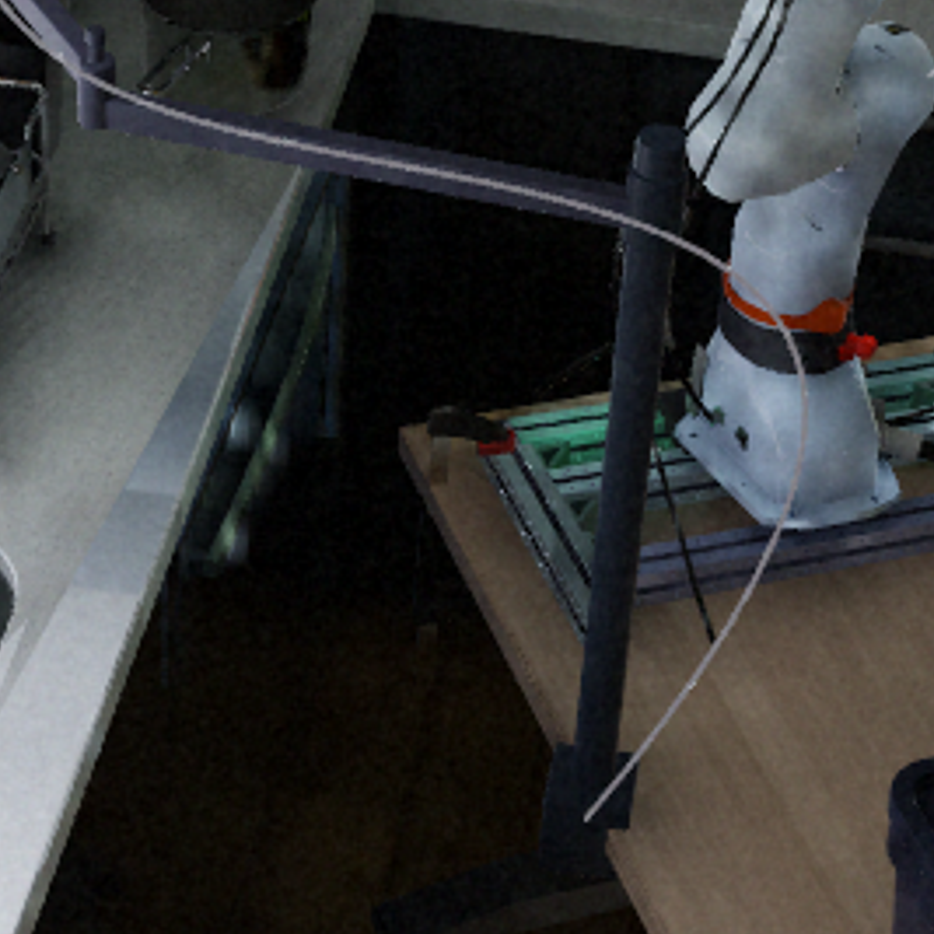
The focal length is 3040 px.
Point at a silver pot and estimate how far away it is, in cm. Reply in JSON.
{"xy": [211, 8], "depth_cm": 299.2}
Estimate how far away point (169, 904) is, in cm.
273.0
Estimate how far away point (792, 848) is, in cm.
241.8
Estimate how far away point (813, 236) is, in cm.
262.2
